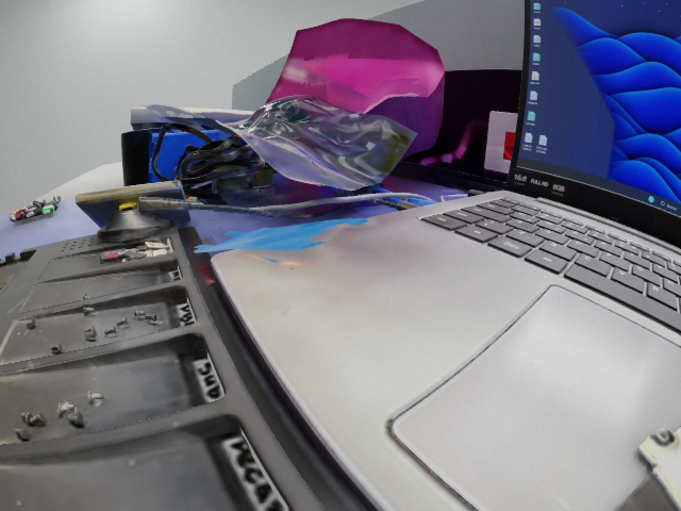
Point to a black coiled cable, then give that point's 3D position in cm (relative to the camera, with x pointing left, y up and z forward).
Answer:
(195, 178), at (12.7, 6.8, 23.6)

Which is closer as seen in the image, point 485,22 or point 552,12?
point 552,12

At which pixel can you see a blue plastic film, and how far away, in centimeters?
[286, 241], 11.9 centimeters

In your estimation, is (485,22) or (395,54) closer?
(395,54)

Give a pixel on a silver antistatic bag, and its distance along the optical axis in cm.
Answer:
(304,143), 27.1 cm

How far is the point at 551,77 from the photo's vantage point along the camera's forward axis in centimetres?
17.8

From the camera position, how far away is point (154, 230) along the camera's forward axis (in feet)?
0.451

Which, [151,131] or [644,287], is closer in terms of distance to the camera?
[644,287]

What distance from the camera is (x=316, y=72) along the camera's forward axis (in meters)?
0.330

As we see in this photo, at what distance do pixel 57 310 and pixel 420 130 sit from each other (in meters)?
0.390

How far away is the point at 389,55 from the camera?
273mm

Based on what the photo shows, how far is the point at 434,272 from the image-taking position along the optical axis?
99mm

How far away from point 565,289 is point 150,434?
125 millimetres

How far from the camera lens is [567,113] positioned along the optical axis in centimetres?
17.5

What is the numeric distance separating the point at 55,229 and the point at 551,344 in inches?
12.66

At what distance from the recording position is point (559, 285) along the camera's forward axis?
0.285 ft

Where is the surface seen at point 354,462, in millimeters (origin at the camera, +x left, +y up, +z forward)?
(-2, -33, 40)

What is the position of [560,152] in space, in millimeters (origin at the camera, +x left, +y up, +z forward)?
(-178, 83, 188)

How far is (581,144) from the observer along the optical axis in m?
0.171

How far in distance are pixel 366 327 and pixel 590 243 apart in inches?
5.50

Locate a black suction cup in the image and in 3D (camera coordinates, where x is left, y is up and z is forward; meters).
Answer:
[149, 220], at (0.103, 0.019, 0.139)
